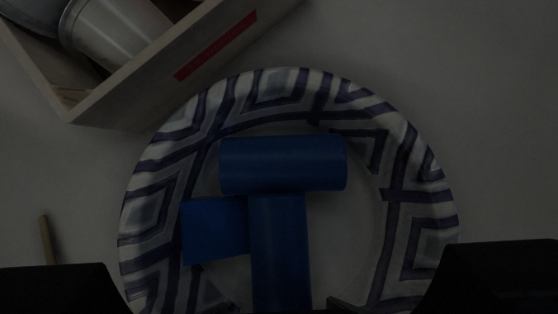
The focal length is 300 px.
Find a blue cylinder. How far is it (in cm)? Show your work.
Pixel: (290, 291)
Opposite edges: (250, 253), (309, 250)
Apparent size = √((309 − 250)² + (253 − 250)²) = 59 px
True size ≈ 2.8 cm
Depth = focal length × true size / apparent size = 300 × 2.8 / 59 = 14.2 cm
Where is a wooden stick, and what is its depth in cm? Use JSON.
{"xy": [44, 225], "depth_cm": 16.6}
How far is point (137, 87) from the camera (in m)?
0.125
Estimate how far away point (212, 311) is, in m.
0.116
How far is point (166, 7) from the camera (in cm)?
17.6
